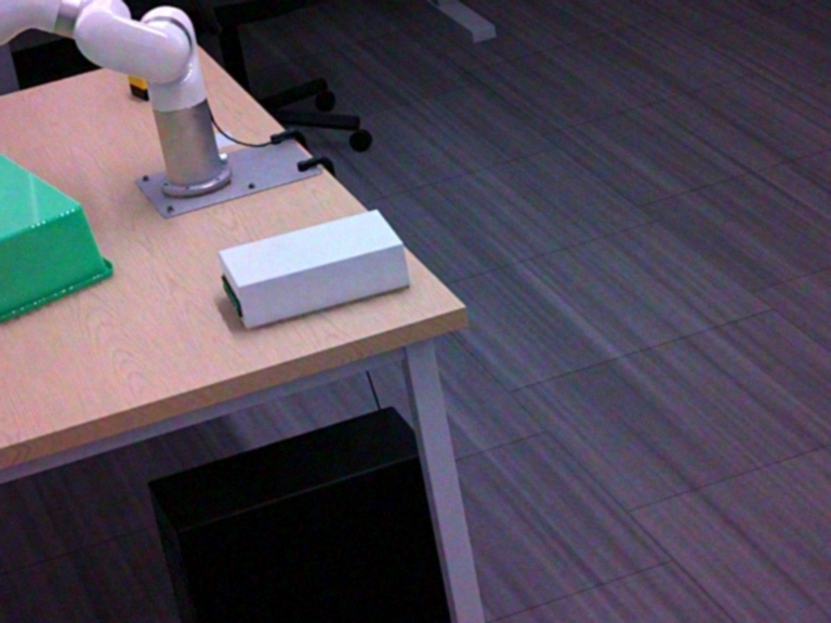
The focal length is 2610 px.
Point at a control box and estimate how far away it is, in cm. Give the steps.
Location: (340, 251)
Edge pixels: (226, 291), (403, 244)
Apparent size = sqrt((403 - 226)^2 + (291 - 244)^2) = 183 px
Real size: about 28.5 cm
Depth = focal length * real size / apparent size = 2610 * 28.5 / 183 = 406.5 cm
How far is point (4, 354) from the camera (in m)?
4.042
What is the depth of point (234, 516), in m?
4.083
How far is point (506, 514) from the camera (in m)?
4.842
